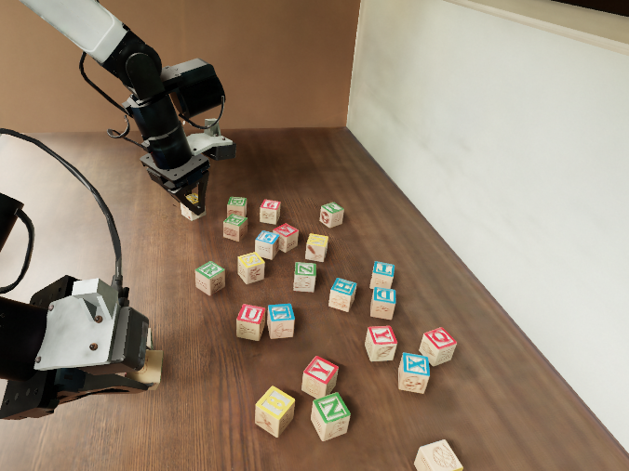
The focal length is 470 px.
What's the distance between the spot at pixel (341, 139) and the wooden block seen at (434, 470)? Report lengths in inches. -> 33.8 inches
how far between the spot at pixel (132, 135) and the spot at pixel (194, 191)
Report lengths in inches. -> 12.5 inches
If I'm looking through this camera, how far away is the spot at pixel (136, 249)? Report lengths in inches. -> 28.4 inches
